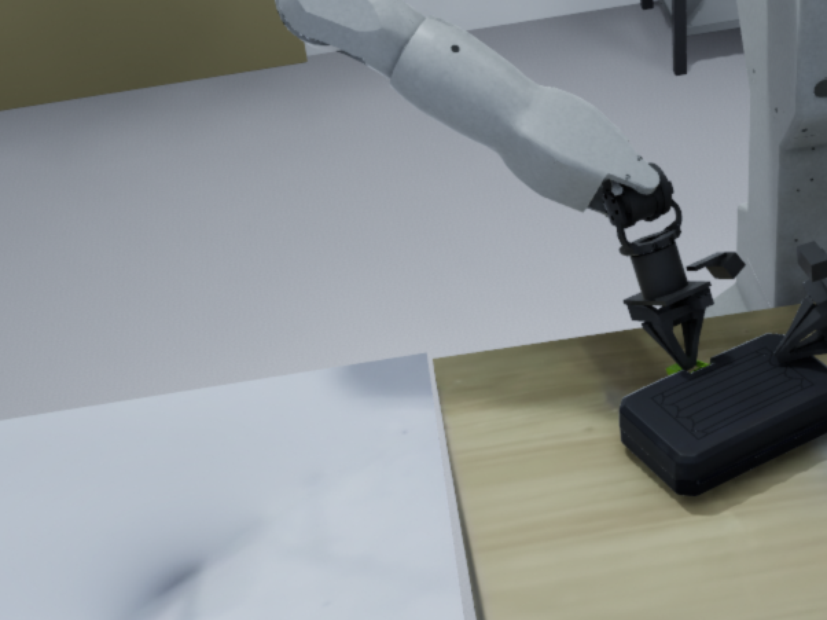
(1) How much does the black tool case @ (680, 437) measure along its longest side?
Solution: 0.25 metres
